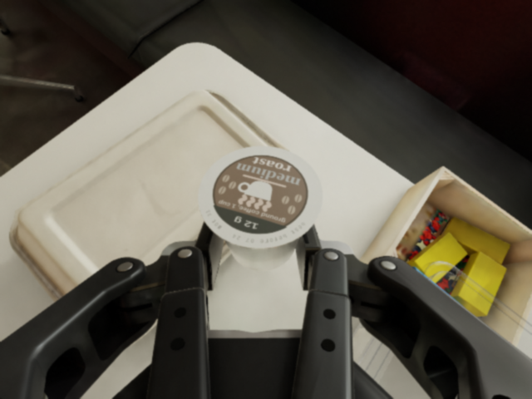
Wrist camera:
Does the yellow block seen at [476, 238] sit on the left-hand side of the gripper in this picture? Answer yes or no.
No.
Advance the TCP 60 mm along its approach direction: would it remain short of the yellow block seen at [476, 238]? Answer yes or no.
Yes.
